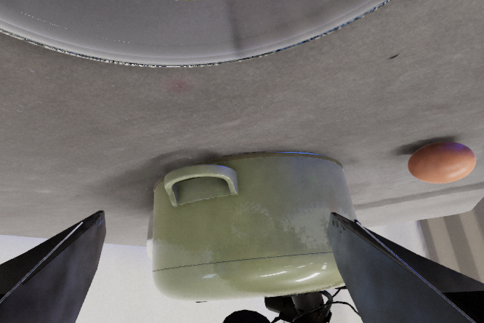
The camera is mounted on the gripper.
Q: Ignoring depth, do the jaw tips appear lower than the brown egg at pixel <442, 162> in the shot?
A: yes
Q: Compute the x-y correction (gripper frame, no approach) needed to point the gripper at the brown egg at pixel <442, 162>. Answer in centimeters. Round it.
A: 23 to the right / 6 down
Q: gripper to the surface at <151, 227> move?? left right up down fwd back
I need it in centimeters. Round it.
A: 7 to the left / 17 down / 26 forward
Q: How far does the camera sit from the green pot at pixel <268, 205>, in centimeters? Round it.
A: 33
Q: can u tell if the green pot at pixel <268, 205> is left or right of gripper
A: right
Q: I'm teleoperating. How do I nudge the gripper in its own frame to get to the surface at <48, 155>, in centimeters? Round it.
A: 14 to the left / 4 down / 18 forward
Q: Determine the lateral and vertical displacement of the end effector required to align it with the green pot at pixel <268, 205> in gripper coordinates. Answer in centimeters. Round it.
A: 5 to the right / 9 down
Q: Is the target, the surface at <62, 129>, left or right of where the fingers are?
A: left
